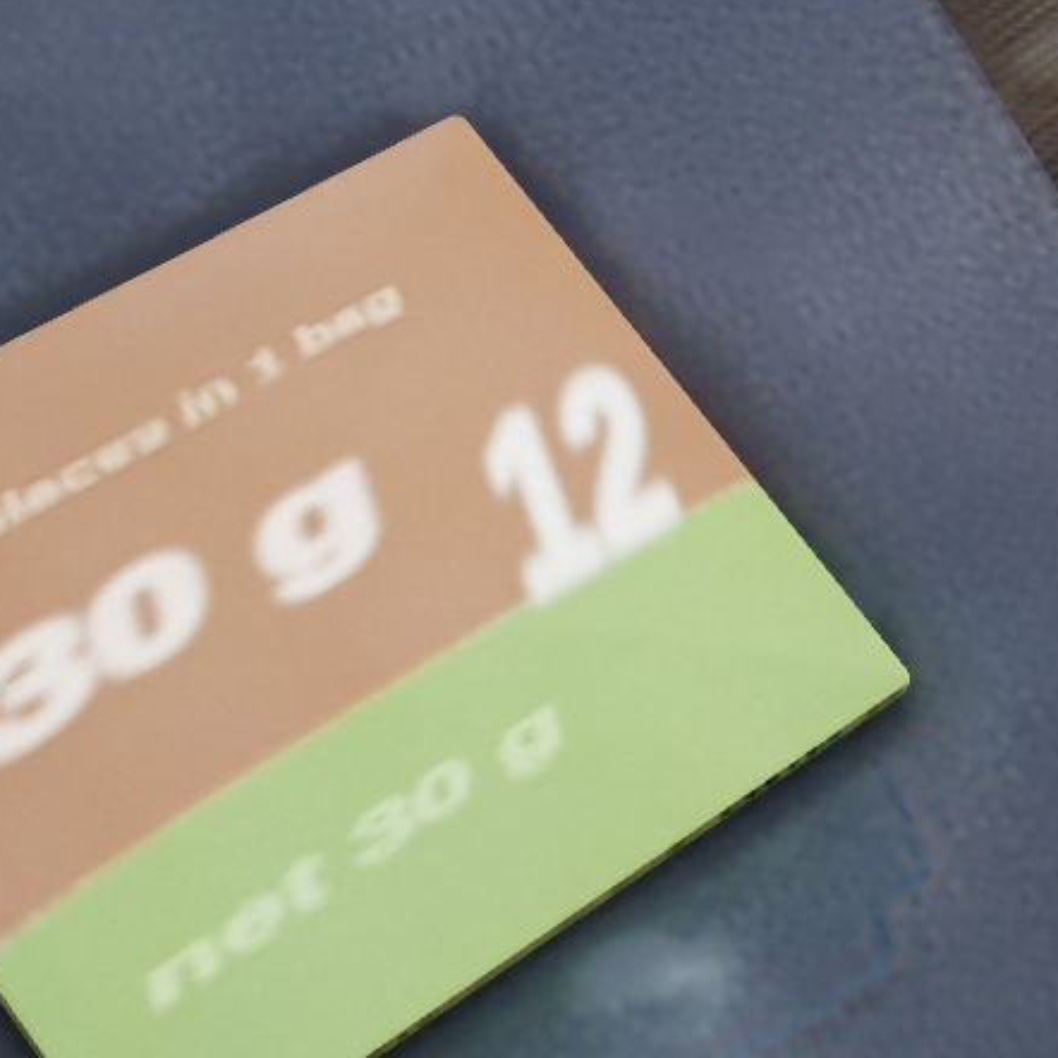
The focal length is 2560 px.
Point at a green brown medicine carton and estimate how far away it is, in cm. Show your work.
Position in the image: (137, 702)
Endpoints: (84, 304), (531, 950)
Size in pixels = √((531 − 84)² + (950 − 304)²) = 786 px
True size ≈ 7.2 cm
Distance = focal length × true size / size in pixels = 2560 × 7.2 / 786 = 23.5 cm
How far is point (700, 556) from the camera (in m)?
0.23
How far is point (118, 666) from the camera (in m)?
0.22
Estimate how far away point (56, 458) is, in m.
0.22
